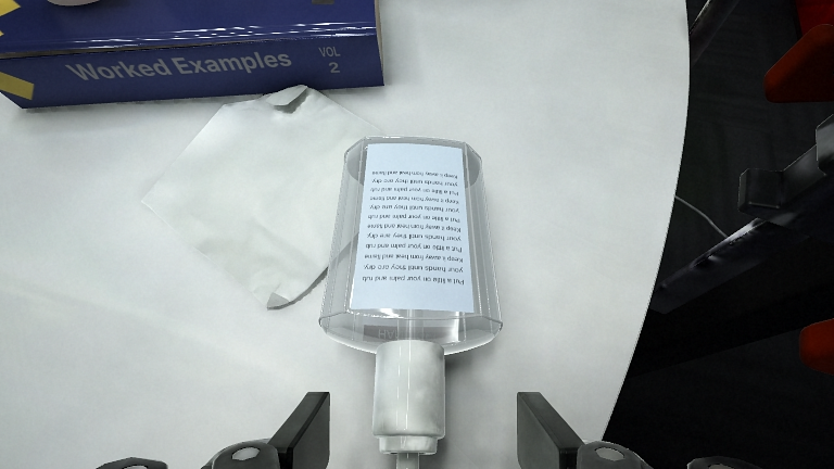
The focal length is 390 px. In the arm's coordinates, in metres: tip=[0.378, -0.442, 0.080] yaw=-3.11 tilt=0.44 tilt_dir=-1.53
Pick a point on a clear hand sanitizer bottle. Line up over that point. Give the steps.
Clear hand sanitizer bottle: pixel (440, 256)
Spot straight below the gripper: (423, 419)
Error right in the image ≈ 0.008 m
Error up in the image ≈ 0.061 m
Image right, in the arm's axes = (cos(yaw), sin(yaw)) = (cos(-3.11), sin(-3.11)) = (-1.000, -0.032)
Image up, in the arm's axes = (-sin(yaw), cos(yaw)) = (0.032, -1.000)
Move = error right · image right + error up · image up = 0.008 · (-1.000, -0.032) + 0.061 · (0.032, -1.000) = (-0.006, -0.061) m
Goal = tip + move = (0.378, -0.442) + (-0.006, -0.061) = (0.372, -0.503) m
Distance to move = √((-0.006)² + (-0.061)²) = 0.061 m
Lined up before the move (within 0.02 m)? 0.061 ≥ 0.02, so no
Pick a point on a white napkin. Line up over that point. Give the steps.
White napkin: pixel (227, 178)
Spot straight below the gripper: (423, 419)
Error right in the image ≈ -0.115 m
Error up in the image ≈ 0.132 m
Image right, in the arm's axes = (cos(yaw), sin(yaw)) = (cos(-3.11), sin(-3.11)) = (-1.000, -0.032)
Image up, in the arm's axes = (-sin(yaw), cos(yaw)) = (0.032, -1.000)
Move = error right · image right + error up · image up = -0.115 · (-1.000, -0.032) + 0.132 · (0.032, -1.000) = (0.119, -0.128) m
Goal = tip + move = (0.378, -0.442) + (0.119, -0.128) = (0.497, -0.570) m
Distance to move = √(0.119² + (-0.128)²) = 0.175 m
Lined up before the move (within 0.02 m)? 0.175 ≥ 0.02, so no
